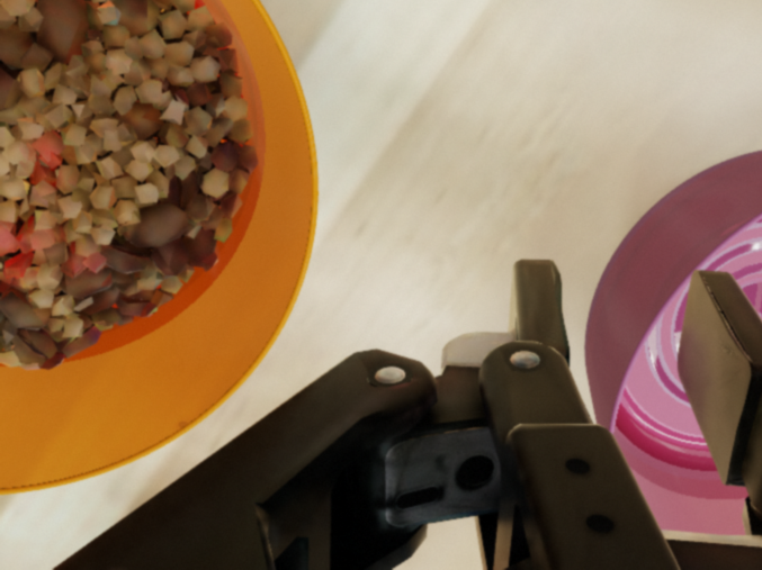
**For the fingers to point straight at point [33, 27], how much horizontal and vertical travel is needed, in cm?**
left by 10.8 and up by 5.0

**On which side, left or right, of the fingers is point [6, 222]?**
left

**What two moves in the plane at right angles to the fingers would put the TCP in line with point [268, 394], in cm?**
left by 7.8 and down by 4.4

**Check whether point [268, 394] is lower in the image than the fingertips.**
yes

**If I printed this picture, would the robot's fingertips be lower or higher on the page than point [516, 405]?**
higher

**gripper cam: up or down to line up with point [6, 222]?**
up

